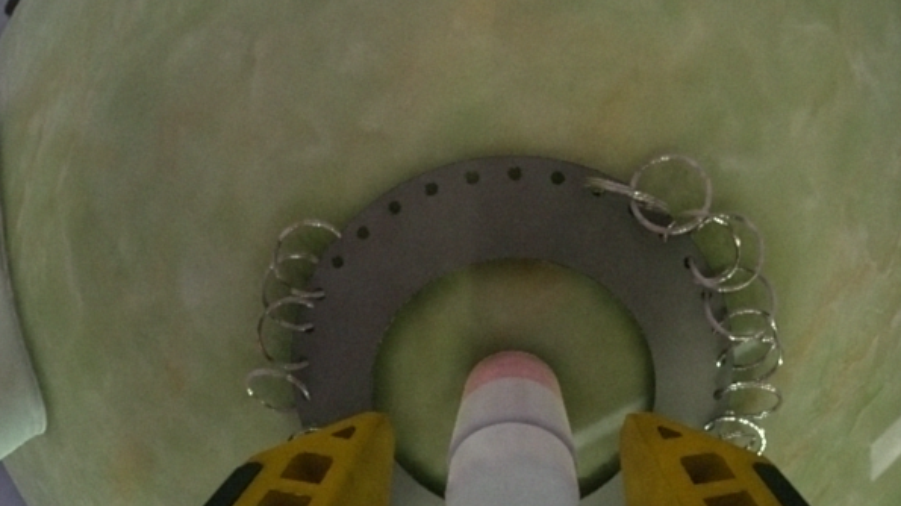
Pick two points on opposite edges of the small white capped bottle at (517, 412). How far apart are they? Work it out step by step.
Actual size ~ 2.5 cm
Edge pixels: (458, 412), (566, 412)
Apparent size = 566 - 458 = 108 px
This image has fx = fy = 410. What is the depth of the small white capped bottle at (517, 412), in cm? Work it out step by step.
Distance from the camera = focal length * actual size / apparent size = 410 * 2.5 / 108 = 9.5 cm
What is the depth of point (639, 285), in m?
0.110
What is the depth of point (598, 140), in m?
0.107
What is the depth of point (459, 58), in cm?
10.4
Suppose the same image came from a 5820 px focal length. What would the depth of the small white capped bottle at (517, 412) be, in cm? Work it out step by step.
Distance from the camera = focal length * actual size / apparent size = 5820 * 2.5 / 108 = 134.7 cm
